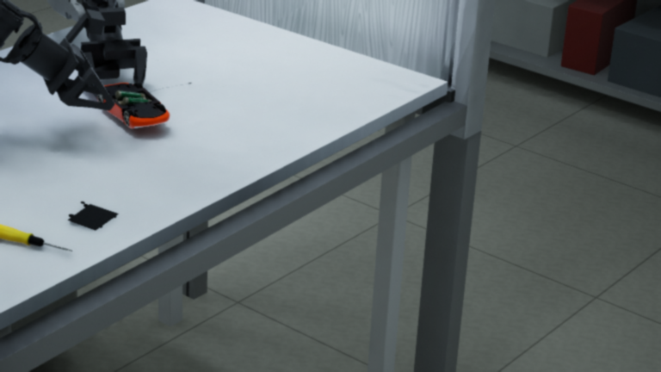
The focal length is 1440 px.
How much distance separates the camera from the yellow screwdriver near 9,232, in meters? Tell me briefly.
1.99 meters or so.
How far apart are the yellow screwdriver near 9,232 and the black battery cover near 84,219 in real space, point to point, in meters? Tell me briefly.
Close to 0.12 meters.
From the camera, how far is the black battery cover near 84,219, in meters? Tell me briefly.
Approximately 2.06 meters.
